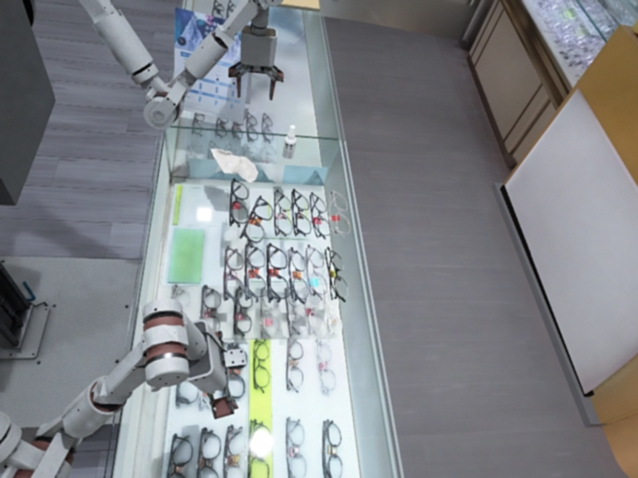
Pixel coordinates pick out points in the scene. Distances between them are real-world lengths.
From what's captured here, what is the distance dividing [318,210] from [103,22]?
63.2cm

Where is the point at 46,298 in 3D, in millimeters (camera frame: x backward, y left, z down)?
(-1491, 880, 192)

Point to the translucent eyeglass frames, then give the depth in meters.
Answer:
(321, 283), 1.100 meters

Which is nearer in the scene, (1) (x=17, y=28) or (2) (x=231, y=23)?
(1) (x=17, y=28)

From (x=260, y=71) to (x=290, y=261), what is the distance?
1.618 ft

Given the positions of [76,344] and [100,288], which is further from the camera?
[100,288]

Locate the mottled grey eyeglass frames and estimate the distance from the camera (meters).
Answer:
[285, 228], 1.172 meters

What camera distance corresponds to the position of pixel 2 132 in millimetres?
696

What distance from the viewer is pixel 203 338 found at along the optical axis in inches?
25.40

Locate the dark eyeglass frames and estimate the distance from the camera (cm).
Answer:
(296, 260), 111.5 cm

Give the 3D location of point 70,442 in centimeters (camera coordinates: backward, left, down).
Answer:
(-68.0, 36.6, 30.0)

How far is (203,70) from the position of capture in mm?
1058

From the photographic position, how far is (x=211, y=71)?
128.7 cm

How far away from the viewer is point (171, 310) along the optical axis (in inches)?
21.35

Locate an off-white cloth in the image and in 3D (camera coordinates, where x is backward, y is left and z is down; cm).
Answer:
(247, 171), at (-126.1, 19.6, -18.5)

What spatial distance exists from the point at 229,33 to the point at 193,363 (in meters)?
0.73

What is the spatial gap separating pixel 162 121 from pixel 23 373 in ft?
2.93

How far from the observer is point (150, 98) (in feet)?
3.29

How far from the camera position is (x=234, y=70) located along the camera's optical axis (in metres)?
1.19

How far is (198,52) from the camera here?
3.405ft

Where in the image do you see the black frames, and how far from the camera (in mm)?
(343,290), 1097 mm

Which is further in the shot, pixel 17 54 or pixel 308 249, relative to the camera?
pixel 308 249
